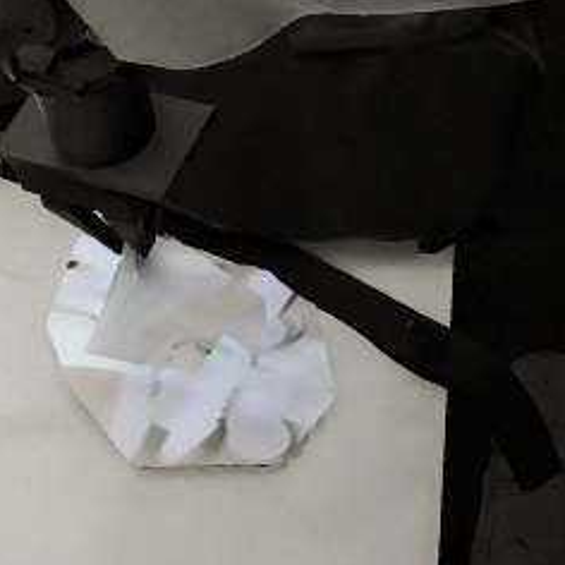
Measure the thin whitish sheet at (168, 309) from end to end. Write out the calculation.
True size ~ 9.6 cm
Edge pixels: (109, 287), (258, 344)
Apparent size = sqrt((258 - 109)**2 + (344 - 287)**2) = 160 px
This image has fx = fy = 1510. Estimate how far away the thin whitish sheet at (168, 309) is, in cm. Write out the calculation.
Distance from the camera = focal length * true size / apparent size = 1510 * 9.6 / 160 = 90.6 cm
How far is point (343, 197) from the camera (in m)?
0.97
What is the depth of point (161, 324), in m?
0.86
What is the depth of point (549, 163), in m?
2.30
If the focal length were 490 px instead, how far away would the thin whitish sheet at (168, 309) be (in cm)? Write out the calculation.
Distance from the camera = focal length * true size / apparent size = 490 * 9.6 / 160 = 29.4 cm
